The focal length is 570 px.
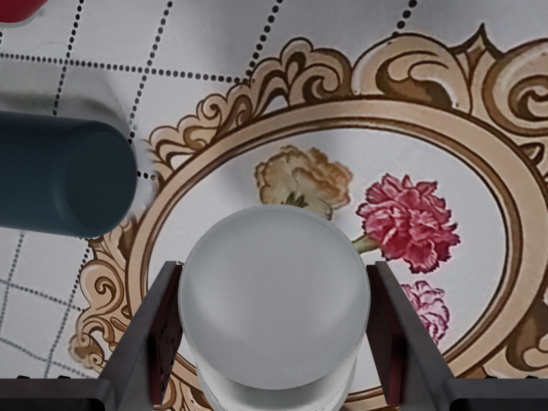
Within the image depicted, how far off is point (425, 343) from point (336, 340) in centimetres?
2.7

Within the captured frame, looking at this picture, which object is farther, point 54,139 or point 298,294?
point 54,139

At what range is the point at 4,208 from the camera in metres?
0.308

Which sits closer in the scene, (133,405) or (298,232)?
(133,405)

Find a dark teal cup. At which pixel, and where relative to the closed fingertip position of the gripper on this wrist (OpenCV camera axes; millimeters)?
[61,187], offset (-108, -38, 104)

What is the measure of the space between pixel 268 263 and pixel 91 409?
0.227 feet

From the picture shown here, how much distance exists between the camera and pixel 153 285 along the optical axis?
0.165m

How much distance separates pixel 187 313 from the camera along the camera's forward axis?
6.17 inches

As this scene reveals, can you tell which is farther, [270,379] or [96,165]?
[96,165]

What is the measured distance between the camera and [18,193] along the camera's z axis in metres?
0.297

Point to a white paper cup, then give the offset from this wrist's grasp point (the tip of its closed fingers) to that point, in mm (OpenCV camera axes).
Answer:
(237, 292), offset (-11, -4, -25)

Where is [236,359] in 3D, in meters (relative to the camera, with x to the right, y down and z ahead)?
(-0.010, 0.041, 0.152)

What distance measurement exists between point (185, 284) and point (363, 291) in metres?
0.050

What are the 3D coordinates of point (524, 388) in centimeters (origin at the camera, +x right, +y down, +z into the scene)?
(4.7, 3.4, 10.7)

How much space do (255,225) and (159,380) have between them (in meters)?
0.050

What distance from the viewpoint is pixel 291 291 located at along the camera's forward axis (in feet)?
0.522

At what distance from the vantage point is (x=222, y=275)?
0.529 ft

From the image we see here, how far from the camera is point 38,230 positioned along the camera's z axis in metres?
0.318

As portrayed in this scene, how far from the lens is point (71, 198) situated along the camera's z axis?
0.294m
